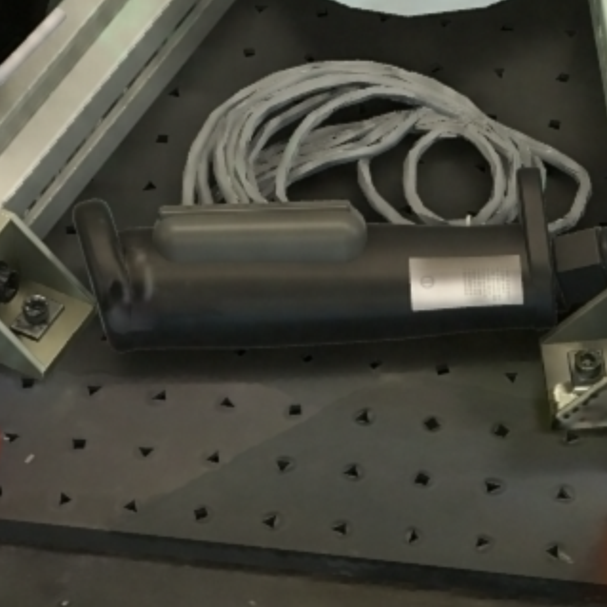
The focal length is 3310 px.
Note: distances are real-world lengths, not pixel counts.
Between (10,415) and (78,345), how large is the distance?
40mm

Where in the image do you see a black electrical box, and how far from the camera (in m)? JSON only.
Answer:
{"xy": [221, 254], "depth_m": 1.207}

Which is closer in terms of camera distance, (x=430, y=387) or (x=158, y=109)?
(x=430, y=387)

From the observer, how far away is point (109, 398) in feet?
4.018

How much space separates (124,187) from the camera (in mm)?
1292

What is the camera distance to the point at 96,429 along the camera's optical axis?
1216 millimetres

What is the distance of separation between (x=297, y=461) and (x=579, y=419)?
0.338 feet

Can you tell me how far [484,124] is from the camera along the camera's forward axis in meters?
1.287

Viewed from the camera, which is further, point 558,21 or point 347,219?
point 558,21

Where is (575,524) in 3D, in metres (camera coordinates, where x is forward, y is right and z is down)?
(1.175, 0.096, 0.078)

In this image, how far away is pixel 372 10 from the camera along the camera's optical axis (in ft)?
4.415

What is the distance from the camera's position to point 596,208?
126.9 cm

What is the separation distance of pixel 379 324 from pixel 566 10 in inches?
7.81

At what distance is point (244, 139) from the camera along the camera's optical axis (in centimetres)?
127.3

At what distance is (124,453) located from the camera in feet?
3.962

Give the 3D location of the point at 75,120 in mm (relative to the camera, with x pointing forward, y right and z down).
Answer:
(1265, -88, -70)

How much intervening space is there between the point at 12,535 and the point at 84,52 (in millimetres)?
212

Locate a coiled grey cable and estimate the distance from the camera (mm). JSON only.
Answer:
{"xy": [238, 170], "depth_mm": 1262}
